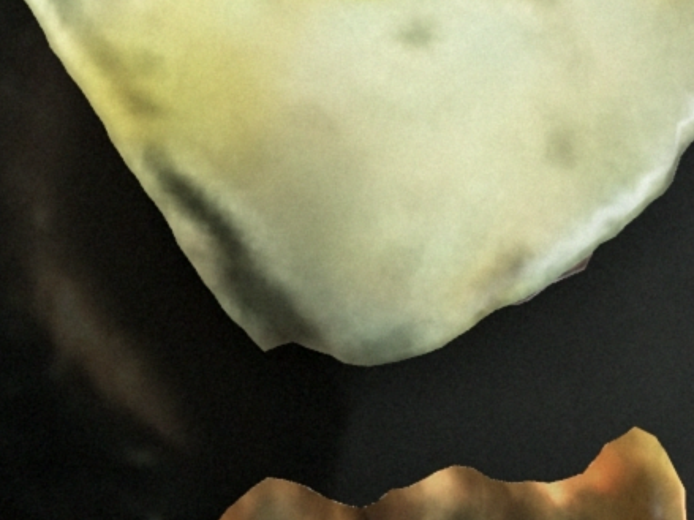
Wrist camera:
Measured from the camera, pixel column 603, row 11 is 5.1 inches away.
Measured from the camera, pixel column 37, row 364 is 5.8 inches away.
Measured from the camera, pixel column 222, row 76 is 5.1 inches away.
